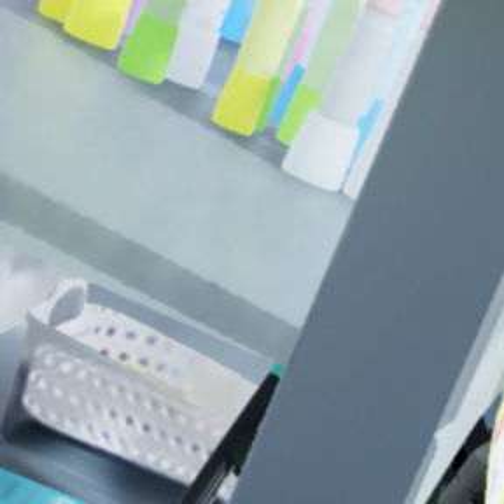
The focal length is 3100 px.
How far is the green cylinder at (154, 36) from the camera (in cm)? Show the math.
Actual size ≈ 1.5 cm
Edge pixels: (133, 29), (174, 43)
Size in the image = √((174 - 133)² + (43 - 29)²) = 43 px
Depth = focal length · actual size / size in the image = 3100 · 1.5 / 43 = 108.1 cm
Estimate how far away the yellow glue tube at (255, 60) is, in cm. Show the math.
Actual size ≈ 1.4 cm
Edge pixels: (238, 54), (276, 68)
Size in the image = √((276 - 238)² + (68 - 54)²) = 40 px
Depth = focal length · actual size / size in the image = 3100 · 1.4 / 40 = 108.5 cm
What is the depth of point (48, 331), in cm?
207.1
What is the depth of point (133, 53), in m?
1.070
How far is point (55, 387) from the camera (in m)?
2.081
